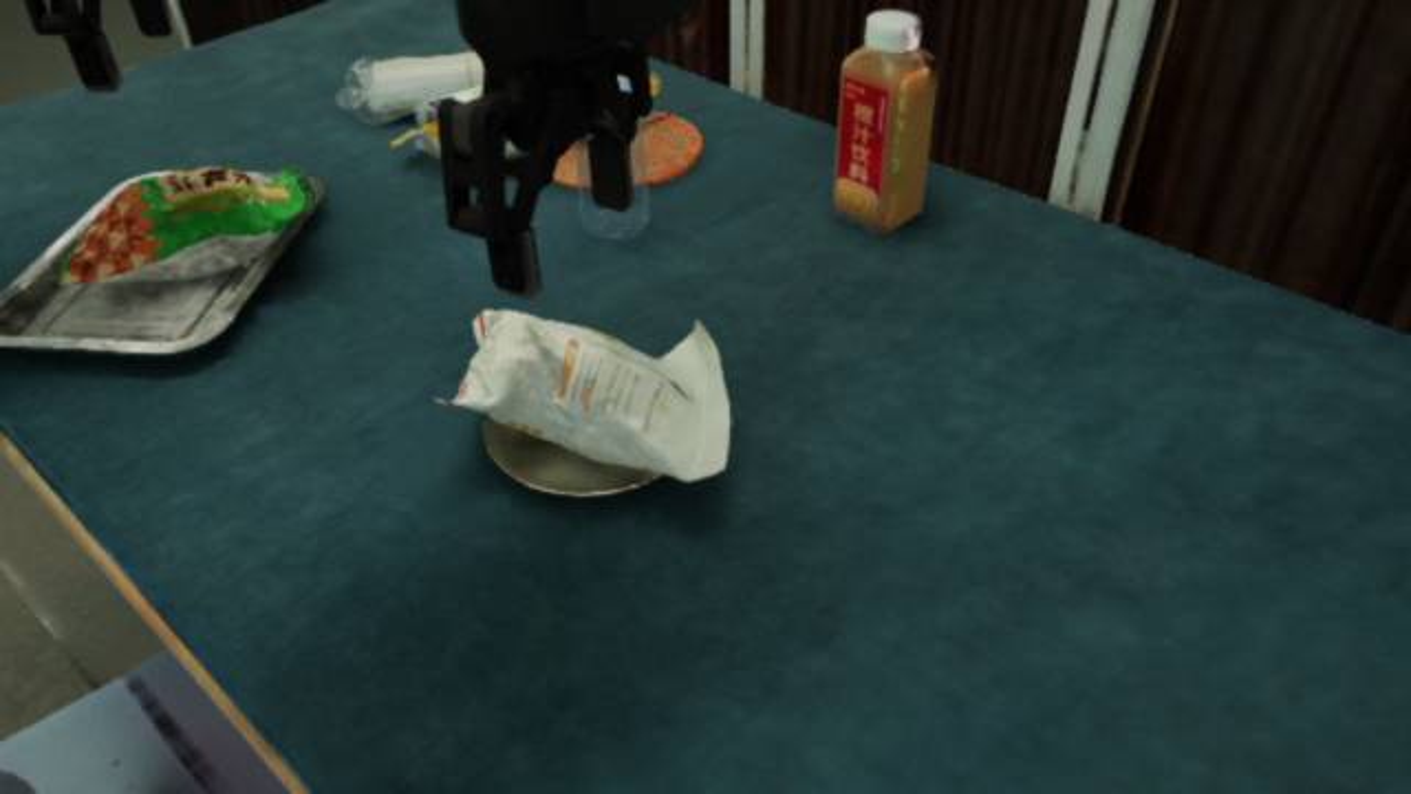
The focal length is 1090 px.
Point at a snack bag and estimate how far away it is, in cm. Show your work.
Pixel: (153, 245)
Opposite edges: (183, 172), (189, 279)
Size in the image = √((189 − 183)² + (279 − 172)²) = 107 px
Physical size ≈ 8.0 cm
Depth = focal length × physical size ÷ size in the image = 1090 × 8.0 ÷ 107 = 81.5 cm
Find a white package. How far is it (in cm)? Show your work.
Pixel: (550, 365)
Opposite edges: (478, 350), (729, 410)
Size in the image = √((729 − 478)² + (410 − 350)²) = 258 px
Physical size ≈ 15.2 cm
Depth = focal length × physical size ÷ size in the image = 1090 × 15.2 ÷ 258 = 64.2 cm
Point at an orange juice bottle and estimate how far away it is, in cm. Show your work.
Pixel: (894, 102)
Opposite edges: (871, 231), (892, 52)
Size in the image = √((892 − 871)² + (231 − 52)²) = 180 px
Physical size ≈ 13.9 cm
Depth = focal length × physical size ÷ size in the image = 1090 × 13.9 ÷ 180 = 84.2 cm
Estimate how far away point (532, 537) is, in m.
0.617
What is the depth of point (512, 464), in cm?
65.7
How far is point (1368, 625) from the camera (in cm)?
55.7
